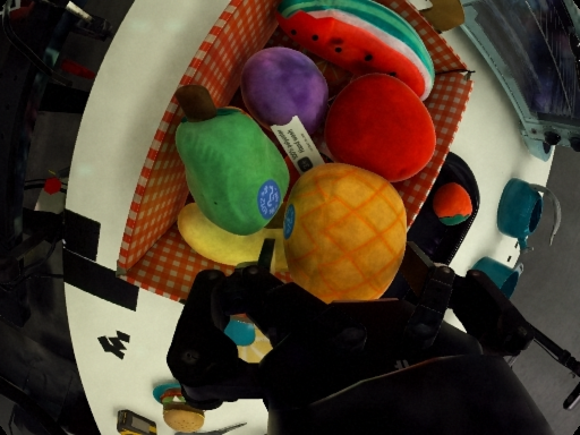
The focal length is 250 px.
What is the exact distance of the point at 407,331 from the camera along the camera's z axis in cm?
7.0

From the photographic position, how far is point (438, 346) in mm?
67

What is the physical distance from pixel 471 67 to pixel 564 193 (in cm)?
78.8

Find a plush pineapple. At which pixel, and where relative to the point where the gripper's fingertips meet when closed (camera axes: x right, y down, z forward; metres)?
[335,241], offset (-0.010, -0.007, -0.045)

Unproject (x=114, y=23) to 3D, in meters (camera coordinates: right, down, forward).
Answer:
(-0.728, -0.809, 0.605)

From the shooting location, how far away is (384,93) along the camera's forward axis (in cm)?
12.6

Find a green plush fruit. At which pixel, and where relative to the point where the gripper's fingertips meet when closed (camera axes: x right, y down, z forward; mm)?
(237, 152), offset (-57, -48, -66)

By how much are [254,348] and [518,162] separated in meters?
0.57

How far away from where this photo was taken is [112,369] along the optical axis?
0.870 ft

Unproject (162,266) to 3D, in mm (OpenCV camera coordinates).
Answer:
(-91, 35, 156)

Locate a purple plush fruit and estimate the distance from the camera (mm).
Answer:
(267, 94), 137 mm

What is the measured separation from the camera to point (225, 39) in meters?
0.11

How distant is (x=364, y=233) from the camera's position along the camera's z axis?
0.12 m

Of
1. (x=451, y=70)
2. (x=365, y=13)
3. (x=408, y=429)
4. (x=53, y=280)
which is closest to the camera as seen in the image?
(x=408, y=429)

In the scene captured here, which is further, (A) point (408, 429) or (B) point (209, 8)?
(B) point (209, 8)

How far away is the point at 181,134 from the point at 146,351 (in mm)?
318

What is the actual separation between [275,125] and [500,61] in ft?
1.11

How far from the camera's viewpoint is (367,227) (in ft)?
0.41

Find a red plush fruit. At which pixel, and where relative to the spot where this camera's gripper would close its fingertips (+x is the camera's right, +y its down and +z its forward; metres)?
[365,126], offset (0.010, -0.072, -0.040)

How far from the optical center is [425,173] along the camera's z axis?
0.17 m

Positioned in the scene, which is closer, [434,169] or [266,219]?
[266,219]

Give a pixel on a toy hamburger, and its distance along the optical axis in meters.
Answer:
[175, 417], 0.246 meters
